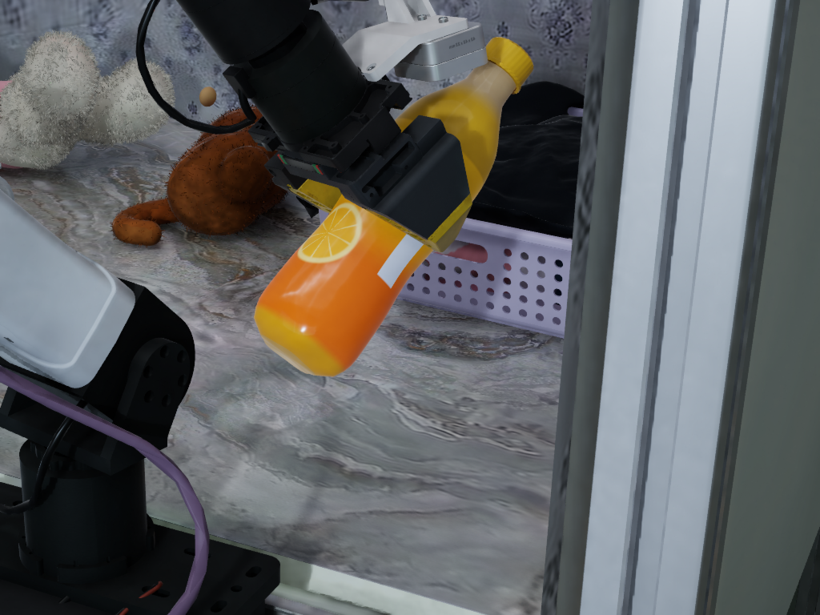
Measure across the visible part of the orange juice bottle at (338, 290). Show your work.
Real size ~ 6.3 cm
Edge pixels: (290, 257), (382, 321)
Size in the image = sqrt((382 - 290)**2 + (321 - 257)**2) = 112 px
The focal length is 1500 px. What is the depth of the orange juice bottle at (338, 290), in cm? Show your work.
Distance = focal length * real size / size in the image = 1500 * 6.3 / 112 = 84.4 cm
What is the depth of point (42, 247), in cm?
67.9
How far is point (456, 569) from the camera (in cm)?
83.4
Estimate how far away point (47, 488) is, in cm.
74.6
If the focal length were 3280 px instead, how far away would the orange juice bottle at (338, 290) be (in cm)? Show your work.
Distance = focal length * real size / size in the image = 3280 * 6.3 / 112 = 184.5 cm
